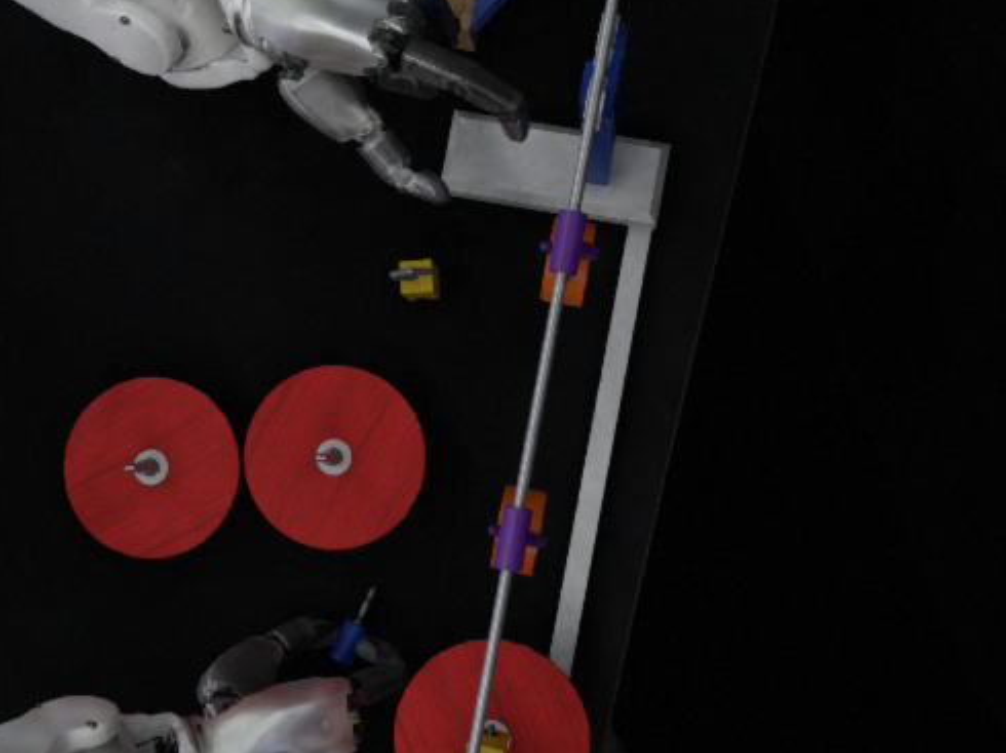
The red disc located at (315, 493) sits 985 millimetres from the camera.
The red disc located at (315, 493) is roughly 124 millimetres across.
